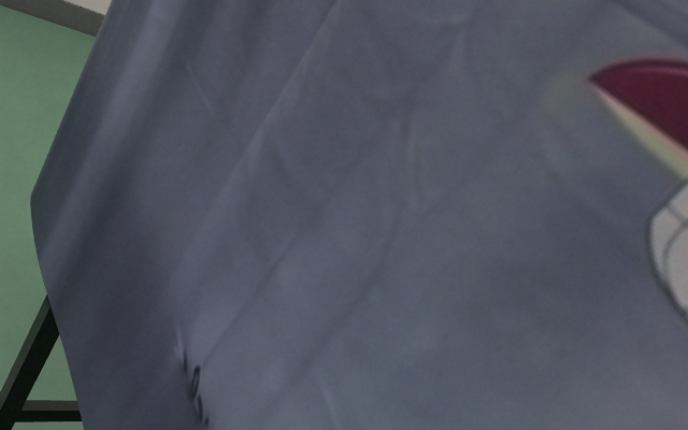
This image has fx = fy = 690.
From the viewpoint of this photo, the spot at pixel [56, 102] is 2.07 m away.
Looking at the spot at pixel [34, 125] and the spot at pixel [19, 401], the camera sits closer to the spot at pixel [19, 401].
The spot at pixel [0, 414] has a depth from the camera of 1.06 m.
From the lens, the spot at pixel [6, 310] is about 1.40 m away.
